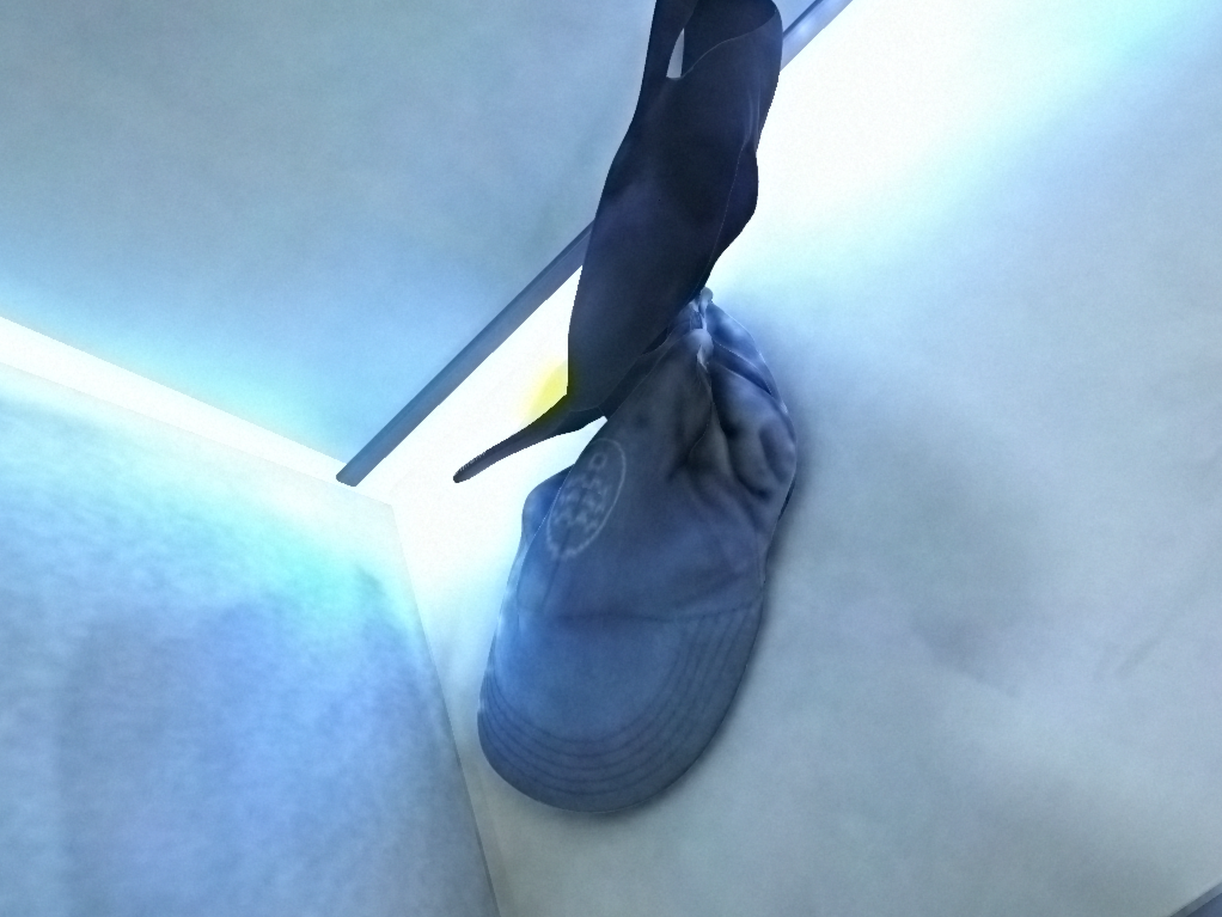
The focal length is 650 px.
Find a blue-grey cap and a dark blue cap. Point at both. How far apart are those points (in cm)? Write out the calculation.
Blue-grey cap: pixel (710, 471), depth ~ 28.4 cm
Dark blue cap: pixel (713, 126), depth ~ 24.0 cm
Difference in the image plane ~ 13.1 cm
Depth difference = 28.4 - 24.0 = 4.4 cm
Total distance = sqrt(difference in the image plane**2 + depth difference**2) = sqrt(13.1**2 + 4.4**2) = 13.8 cm
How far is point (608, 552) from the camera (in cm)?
28.8
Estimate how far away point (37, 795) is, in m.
0.210
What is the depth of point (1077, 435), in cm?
25.9
